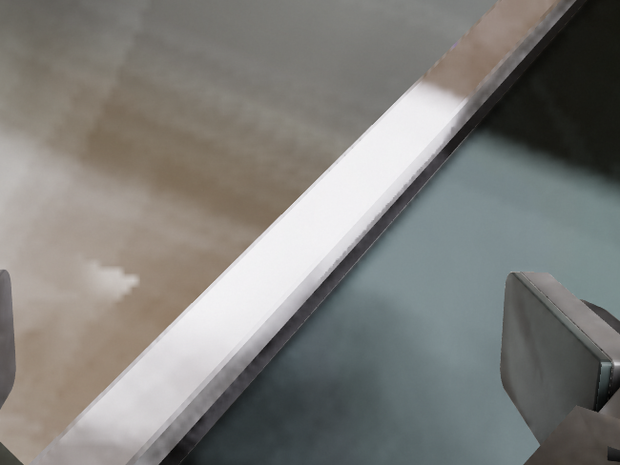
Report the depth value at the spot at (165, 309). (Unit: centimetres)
It's roughly 51.8 cm from the lens.
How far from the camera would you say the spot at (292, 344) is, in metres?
Roughly 0.189 m.
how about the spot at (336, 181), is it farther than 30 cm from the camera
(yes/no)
no
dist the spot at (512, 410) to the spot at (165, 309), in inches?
Looks like 13.9 in.
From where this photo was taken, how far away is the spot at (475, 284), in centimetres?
Close to 21.0 cm.
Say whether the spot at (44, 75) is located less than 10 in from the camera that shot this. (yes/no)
no
